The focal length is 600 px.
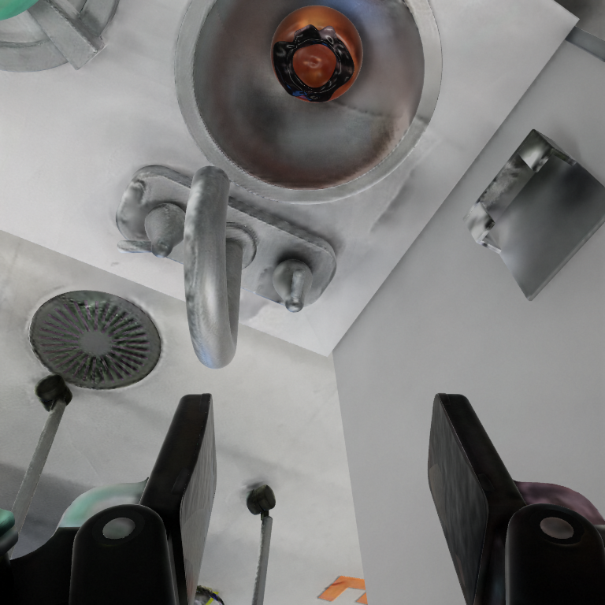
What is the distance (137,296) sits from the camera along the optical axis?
3.271 feet

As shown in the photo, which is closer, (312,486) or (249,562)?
(312,486)

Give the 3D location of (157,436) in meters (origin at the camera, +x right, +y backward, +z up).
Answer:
(-0.286, -1.197, -0.266)

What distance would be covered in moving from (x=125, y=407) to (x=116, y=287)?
278 mm

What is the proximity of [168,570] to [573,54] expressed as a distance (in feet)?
1.259

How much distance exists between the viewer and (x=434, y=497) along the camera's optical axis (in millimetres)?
123

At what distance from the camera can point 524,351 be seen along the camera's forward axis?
303 mm

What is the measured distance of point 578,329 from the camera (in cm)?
27.6

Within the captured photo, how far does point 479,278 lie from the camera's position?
0.362 meters

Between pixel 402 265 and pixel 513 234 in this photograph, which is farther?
pixel 402 265

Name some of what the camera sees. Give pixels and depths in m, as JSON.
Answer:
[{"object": "toy doughnut", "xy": [327, 35], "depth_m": 0.379}, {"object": "toy tap knob", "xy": [157, 220], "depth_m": 0.385}]

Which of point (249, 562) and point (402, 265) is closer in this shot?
point (402, 265)

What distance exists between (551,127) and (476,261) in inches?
3.49

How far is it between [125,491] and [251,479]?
4.093 ft

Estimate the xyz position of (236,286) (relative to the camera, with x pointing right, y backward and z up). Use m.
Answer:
(-0.041, -0.374, 0.010)

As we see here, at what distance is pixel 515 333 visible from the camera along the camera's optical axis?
0.314m

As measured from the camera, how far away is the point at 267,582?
60.48 inches

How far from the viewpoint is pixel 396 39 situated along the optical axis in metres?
0.386
